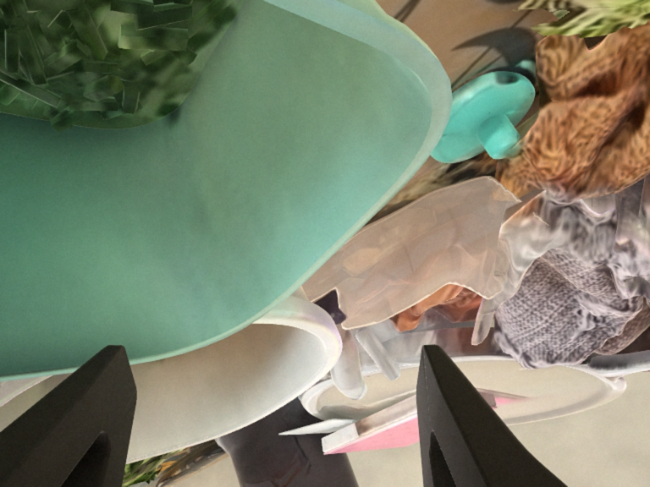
(1) From the fingertips, how far forward (along the gripper axis) is the teal lid at (x=496, y=101)? I need it in m. Reply in plain English.
Solution: The teal lid at (x=496, y=101) lies ahead of the gripper tips, along the gripper axis, by 0.220 m.
(2) From the fingertips, how far forward (along the gripper axis) is the point at (x=575, y=176)? I need it in m. Reply in plain English.
Solution: The point at (x=575, y=176) lies ahead of the gripper tips, along the gripper axis, by 0.194 m.
(3) From the fingertips, how far forward (along the gripper axis) is the point at (x=568, y=300)? I need it in m. Reply in plain English.
Solution: The point at (x=568, y=300) lies ahead of the gripper tips, along the gripper axis, by 0.213 m.
(4) From the fingertips, how far forward (along the gripper axis) is the point at (x=228, y=84)? I need it in m. Reply in plain English.
Solution: The point at (x=228, y=84) lies ahead of the gripper tips, along the gripper axis, by 0.085 m.
(5) The teal lid at (x=496, y=101) sideways from the fingers: how far? I need it in m. Reply in plain English.
Solution: Measured sideways from the fingers, the position of the teal lid at (x=496, y=101) is 0.100 m to the right.
